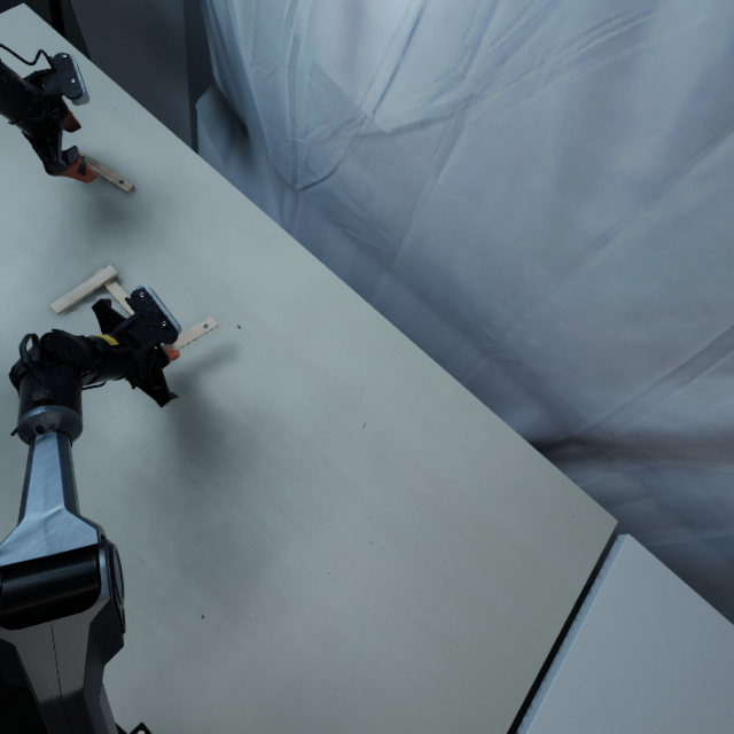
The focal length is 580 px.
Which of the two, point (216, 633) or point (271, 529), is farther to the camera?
point (271, 529)

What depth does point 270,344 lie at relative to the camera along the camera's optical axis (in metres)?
0.96

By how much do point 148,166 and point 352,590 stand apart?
780 millimetres

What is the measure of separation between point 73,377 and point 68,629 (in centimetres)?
25.6

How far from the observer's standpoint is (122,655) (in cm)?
75.0

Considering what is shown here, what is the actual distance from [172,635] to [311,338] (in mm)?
483

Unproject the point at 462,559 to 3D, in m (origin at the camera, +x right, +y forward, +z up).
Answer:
(0.151, 0.918, -0.303)

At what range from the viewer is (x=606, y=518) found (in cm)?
101.2

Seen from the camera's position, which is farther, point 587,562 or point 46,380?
point 587,562

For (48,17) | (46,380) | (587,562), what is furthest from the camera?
(48,17)

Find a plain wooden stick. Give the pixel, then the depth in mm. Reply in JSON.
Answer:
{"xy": [63, 305], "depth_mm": 878}

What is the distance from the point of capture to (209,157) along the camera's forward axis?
147.7cm

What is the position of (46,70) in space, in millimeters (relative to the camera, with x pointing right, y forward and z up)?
(-438, 795, 405)

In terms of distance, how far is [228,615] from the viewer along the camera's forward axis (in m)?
0.80

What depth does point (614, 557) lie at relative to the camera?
98.9 centimetres

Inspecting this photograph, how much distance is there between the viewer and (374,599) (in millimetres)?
860

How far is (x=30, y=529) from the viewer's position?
0.49 meters

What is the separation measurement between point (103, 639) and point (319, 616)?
1.338 feet
